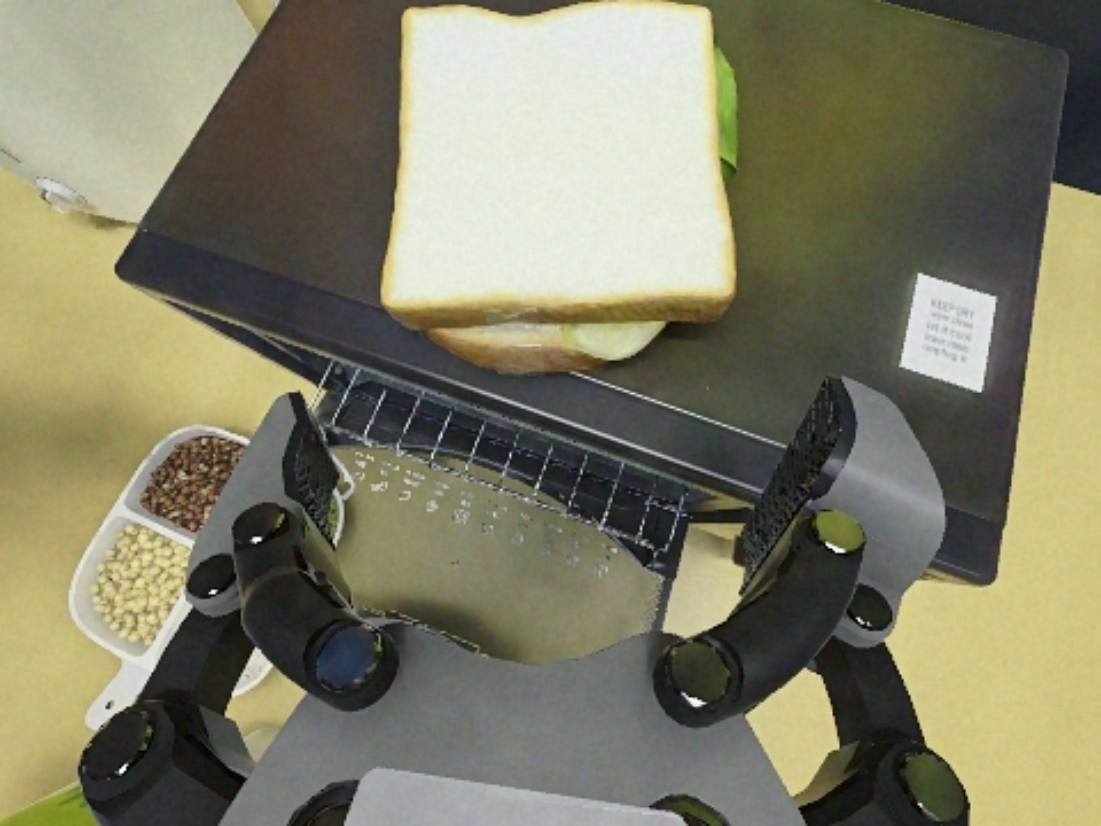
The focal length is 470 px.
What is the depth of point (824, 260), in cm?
18.1
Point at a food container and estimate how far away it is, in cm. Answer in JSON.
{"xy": [90, 622], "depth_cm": 32.2}
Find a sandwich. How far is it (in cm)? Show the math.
Location: (595, 203)
Edges: (558, 9), (558, 371)
Apparent span = 371 − 9 = 362 px
Physical span ≈ 12.6 cm
Distance from the camera = focal length × physical span ÷ apparent span = 470 × 12.6 ÷ 362 = 16.4 cm
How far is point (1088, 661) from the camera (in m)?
0.325
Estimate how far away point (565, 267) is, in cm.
14.7
